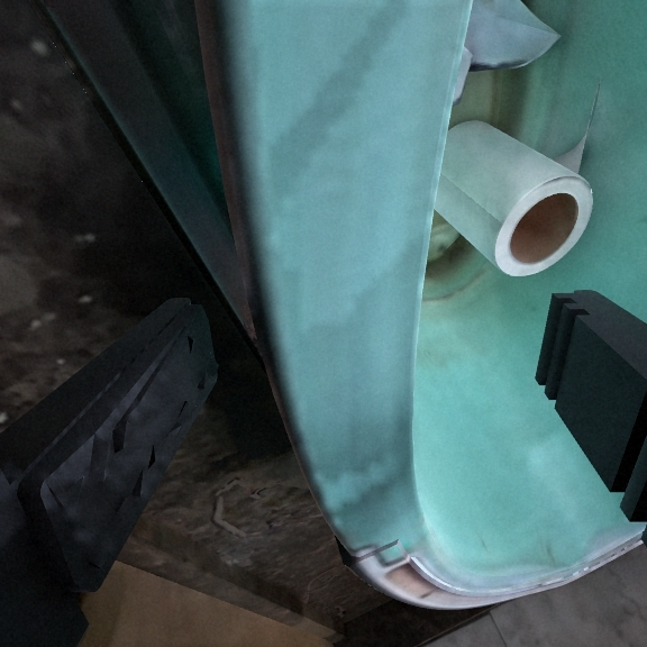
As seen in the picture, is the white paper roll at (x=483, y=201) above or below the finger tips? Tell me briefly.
In the picture, the white paper roll at (x=483, y=201) is above the finger tips.
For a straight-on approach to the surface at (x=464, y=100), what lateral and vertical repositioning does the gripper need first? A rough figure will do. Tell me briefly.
Jog 7 centimetres to the right and 5 centimetres up.
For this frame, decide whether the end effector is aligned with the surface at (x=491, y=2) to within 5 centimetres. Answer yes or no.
No.
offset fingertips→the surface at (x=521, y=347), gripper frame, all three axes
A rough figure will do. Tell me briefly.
Roughly 13 centimetres to the right, 14 centimetres down and 23 centimetres forward.
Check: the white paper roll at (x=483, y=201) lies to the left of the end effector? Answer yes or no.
No.
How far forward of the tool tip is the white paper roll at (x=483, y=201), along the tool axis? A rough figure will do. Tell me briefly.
20 centimetres more.
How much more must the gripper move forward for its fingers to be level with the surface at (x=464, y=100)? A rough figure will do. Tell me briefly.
Looks like 27 centimetres.
